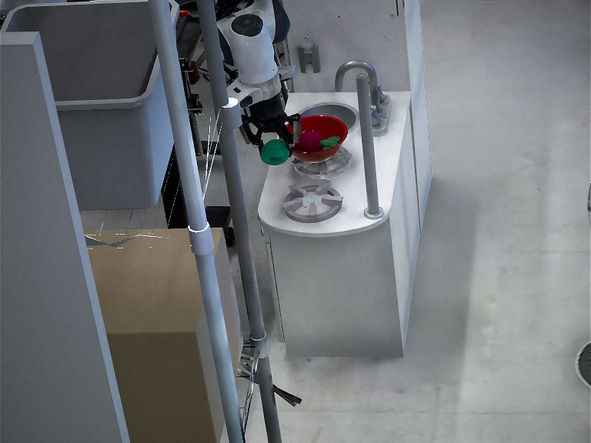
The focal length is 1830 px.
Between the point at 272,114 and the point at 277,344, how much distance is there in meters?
0.665

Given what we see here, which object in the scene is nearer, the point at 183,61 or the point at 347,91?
the point at 183,61

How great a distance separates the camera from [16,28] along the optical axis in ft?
9.243

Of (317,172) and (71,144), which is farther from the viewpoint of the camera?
(317,172)

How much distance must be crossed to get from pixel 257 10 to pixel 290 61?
0.469 meters

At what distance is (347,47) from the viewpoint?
4394 millimetres

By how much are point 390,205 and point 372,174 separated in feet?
0.400

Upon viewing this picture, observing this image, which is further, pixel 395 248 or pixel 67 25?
pixel 395 248

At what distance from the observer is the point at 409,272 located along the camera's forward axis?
443.4cm

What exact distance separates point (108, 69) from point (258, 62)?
3.487 feet

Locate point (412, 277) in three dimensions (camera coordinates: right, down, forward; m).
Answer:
(0.287, 0.137, 4.499)

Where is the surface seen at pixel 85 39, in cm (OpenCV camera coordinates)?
(-32.7, -28.3, 284.3)

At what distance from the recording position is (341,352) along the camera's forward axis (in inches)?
170.27

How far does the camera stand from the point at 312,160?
4.155 metres

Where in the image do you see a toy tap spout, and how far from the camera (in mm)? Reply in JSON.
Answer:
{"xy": [340, 86], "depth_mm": 4294}

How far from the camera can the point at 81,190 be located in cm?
269.5

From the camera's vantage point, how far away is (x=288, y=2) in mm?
4344

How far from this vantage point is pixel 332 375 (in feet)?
14.050

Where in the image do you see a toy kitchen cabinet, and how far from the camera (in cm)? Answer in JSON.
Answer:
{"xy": [276, 309], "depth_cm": 427.4}
